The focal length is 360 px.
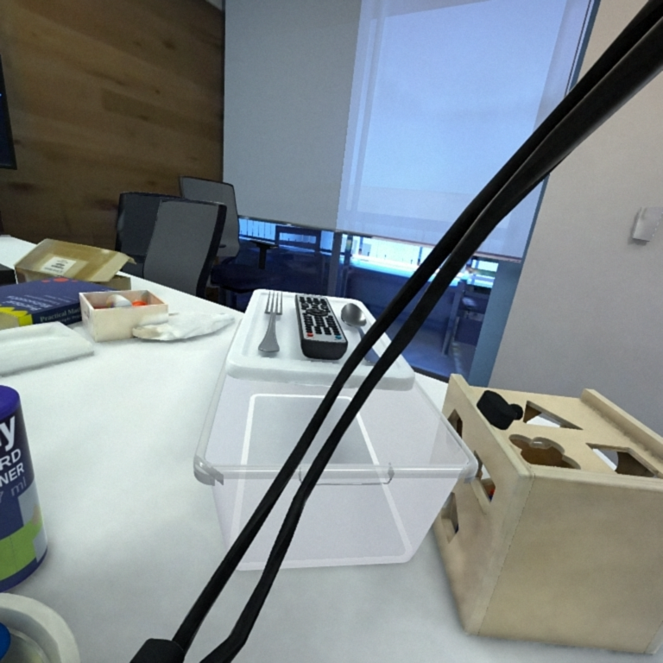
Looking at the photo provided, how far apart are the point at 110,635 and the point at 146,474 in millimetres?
151

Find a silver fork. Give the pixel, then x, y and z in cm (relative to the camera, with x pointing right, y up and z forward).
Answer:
(265, 345), at (-7.1, -1.5, 38.4)

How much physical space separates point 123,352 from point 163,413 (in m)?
0.225

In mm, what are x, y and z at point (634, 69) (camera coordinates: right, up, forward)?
(46, 40, 54)

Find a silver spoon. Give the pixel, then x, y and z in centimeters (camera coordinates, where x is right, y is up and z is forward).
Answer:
(352, 314), at (3.1, 2.5, 52.8)

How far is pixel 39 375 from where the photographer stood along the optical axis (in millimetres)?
523

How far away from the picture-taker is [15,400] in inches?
9.00

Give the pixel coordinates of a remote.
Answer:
[312,316]

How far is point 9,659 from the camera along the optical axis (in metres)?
0.184

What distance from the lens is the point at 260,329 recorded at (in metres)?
0.451

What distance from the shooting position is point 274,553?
12.6 centimetres

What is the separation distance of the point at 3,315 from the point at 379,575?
2.423 ft

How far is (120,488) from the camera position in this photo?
0.344 m

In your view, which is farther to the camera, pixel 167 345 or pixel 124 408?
pixel 167 345

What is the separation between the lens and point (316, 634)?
0.244m

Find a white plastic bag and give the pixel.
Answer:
(167, 331)

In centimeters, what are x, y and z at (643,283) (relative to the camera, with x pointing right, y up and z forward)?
(113.6, 17.4, 129.4)

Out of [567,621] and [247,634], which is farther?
[567,621]

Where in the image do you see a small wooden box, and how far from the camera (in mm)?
[141,316], 686 mm

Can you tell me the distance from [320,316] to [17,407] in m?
0.299

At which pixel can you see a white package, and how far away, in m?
(34, 344), 0.546 m

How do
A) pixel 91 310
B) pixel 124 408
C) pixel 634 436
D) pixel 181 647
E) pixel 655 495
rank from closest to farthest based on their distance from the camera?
pixel 181 647 < pixel 655 495 < pixel 634 436 < pixel 124 408 < pixel 91 310

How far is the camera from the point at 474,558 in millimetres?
252
